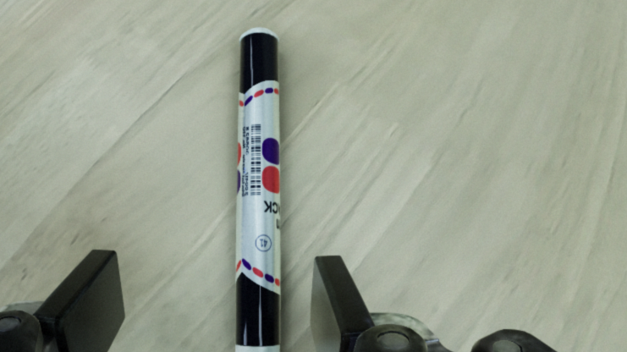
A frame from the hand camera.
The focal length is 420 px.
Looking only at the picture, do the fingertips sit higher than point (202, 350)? Yes.
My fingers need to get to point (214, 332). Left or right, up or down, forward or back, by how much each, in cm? 0.4cm to the left, 3.1cm down, 2.1cm forward.
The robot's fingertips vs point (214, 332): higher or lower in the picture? Higher.
